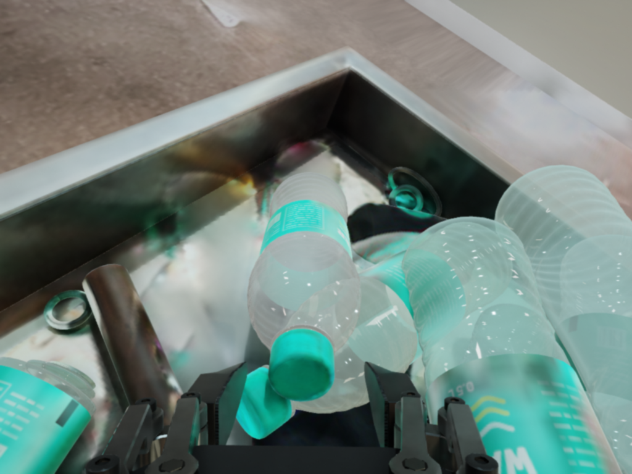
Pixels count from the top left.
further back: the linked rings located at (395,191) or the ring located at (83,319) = the linked rings
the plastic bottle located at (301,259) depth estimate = 9 inches
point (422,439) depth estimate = 4 inches
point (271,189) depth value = 16 inches
